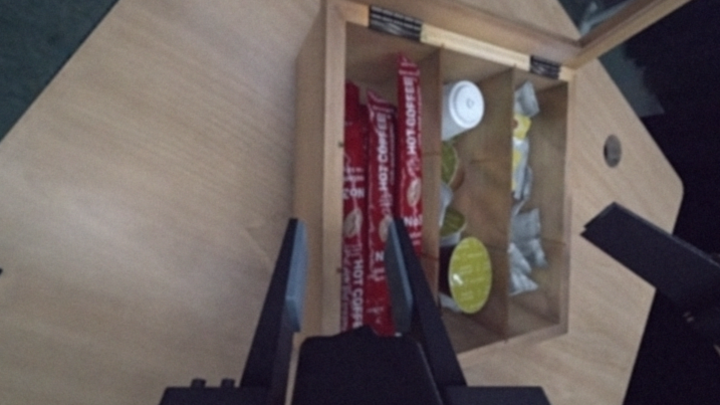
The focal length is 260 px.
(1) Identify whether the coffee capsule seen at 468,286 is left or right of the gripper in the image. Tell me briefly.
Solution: Looks like right.
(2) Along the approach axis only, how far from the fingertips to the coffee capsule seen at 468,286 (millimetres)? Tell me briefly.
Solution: The coffee capsule seen at 468,286 is 15 mm ahead.
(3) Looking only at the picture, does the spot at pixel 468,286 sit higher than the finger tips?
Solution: No.
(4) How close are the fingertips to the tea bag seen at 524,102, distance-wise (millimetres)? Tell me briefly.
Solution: roughly 215 mm
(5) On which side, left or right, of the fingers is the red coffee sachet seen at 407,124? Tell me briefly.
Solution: I'd say right.
